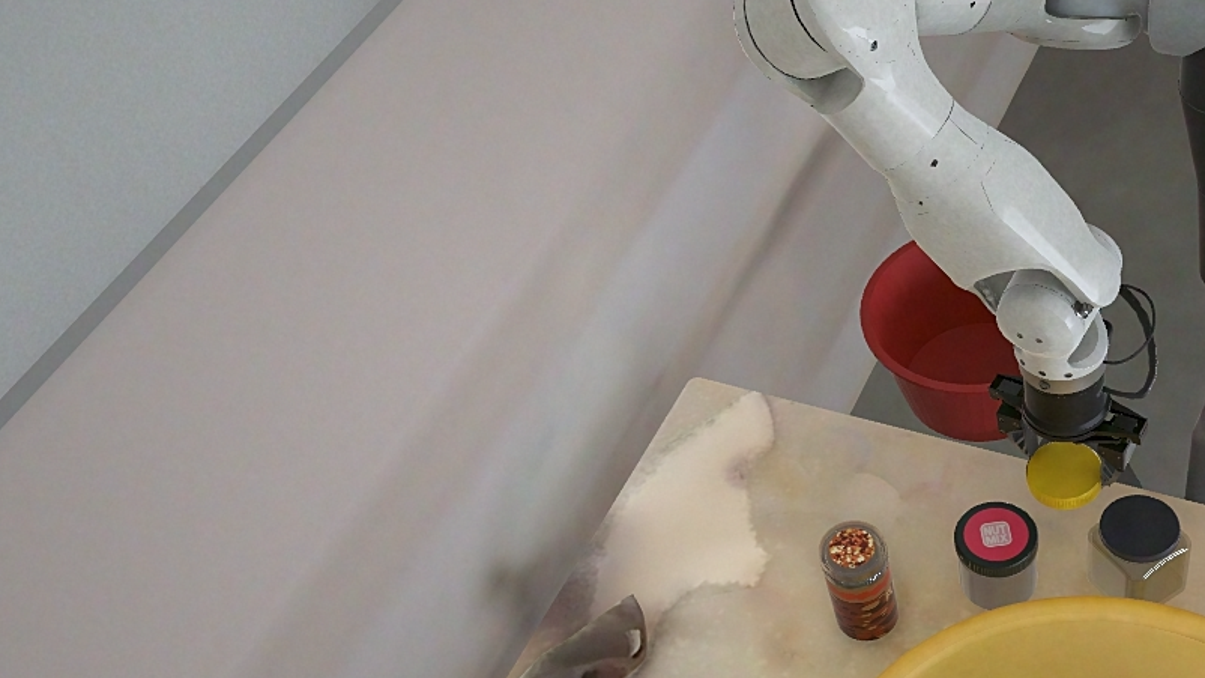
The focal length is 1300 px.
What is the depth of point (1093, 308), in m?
1.06
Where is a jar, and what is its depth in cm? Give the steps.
Location: (876, 618)
Opposite edges: (834, 609), (895, 596)
Size in pixels = √((895 - 834)² + (609 - 596)²) = 62 px
Real size ≈ 6.2 cm
Depth = focal length · real size / size in pixels = 1300 · 6.2 / 62 = 130.0 cm
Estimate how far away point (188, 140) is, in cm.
100.3
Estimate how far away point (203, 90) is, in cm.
100.4
